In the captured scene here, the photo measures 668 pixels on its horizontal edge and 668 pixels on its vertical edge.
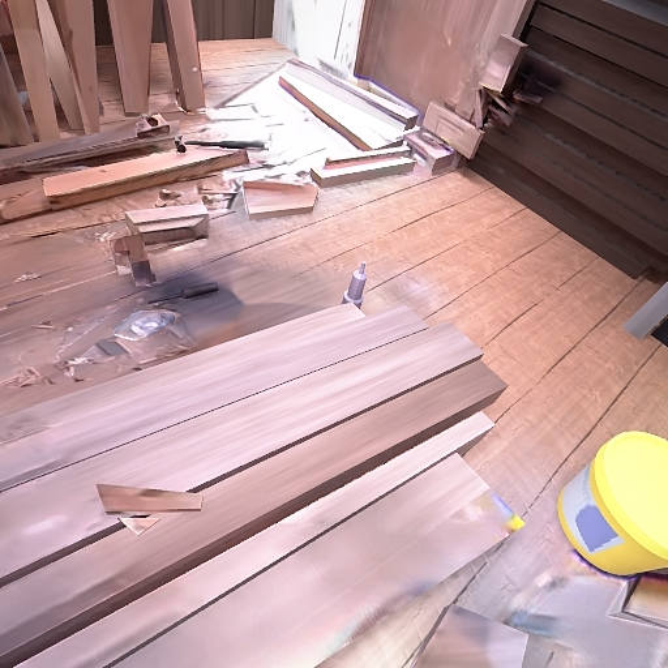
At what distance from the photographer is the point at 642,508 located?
87.6cm

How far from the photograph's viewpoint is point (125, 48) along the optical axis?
1.781 metres

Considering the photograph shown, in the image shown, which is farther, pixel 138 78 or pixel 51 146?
pixel 138 78

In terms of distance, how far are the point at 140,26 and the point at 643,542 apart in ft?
7.609

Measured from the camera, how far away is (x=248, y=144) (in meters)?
1.744

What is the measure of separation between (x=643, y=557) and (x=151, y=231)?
148.4cm

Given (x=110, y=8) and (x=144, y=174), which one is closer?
(x=144, y=174)

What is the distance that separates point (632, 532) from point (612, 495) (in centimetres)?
7.2

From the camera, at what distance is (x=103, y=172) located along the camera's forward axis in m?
1.494

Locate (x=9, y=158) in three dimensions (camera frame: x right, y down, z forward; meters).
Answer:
(-1.054, -0.570, 1.446)

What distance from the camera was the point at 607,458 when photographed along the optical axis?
925mm

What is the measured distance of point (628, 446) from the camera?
0.969m

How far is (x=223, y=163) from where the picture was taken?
173.4cm

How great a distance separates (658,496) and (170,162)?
1.719 meters

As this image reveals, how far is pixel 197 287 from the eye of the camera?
4.191ft

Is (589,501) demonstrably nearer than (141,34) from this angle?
Yes

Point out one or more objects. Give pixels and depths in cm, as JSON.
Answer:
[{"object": "glue bottle", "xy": [356, 294], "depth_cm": 130.0}]

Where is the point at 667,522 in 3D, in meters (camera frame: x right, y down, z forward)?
(0.648, 0.367, 0.865)
